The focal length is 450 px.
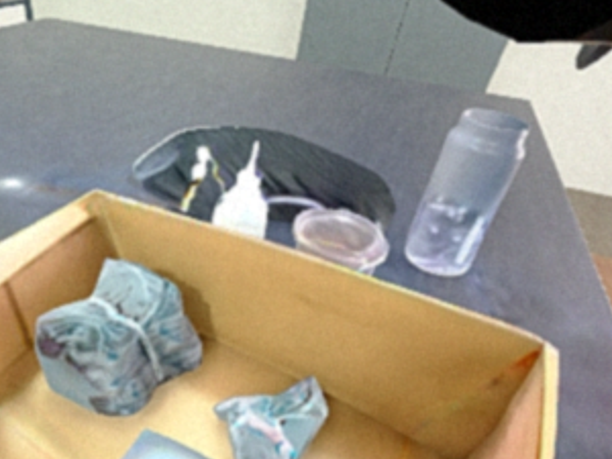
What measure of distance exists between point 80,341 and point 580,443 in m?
0.389

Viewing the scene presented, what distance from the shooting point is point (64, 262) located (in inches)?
10.97

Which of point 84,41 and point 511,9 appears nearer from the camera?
point 511,9

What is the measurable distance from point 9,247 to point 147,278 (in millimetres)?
88

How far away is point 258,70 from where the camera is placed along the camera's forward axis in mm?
1207

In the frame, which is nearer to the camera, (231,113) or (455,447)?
(455,447)

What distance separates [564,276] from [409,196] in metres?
0.216

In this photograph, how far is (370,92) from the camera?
1.172 meters

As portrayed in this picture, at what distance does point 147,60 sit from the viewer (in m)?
1.146

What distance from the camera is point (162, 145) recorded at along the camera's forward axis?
1.820ft

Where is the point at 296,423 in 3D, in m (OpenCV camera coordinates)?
(-0.009, 0.116, 0.257)

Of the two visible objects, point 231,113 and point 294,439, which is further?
point 231,113

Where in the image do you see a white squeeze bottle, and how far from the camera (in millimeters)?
[243, 215], 422 millimeters

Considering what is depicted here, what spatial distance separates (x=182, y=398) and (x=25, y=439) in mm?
99

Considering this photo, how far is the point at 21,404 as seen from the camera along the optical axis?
24.1 centimetres

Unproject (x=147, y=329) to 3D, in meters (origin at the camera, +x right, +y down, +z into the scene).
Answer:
(-0.097, 0.060, 0.245)

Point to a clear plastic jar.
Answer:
(496, 143)

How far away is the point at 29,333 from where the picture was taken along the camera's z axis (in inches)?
10.42

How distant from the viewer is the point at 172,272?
303mm
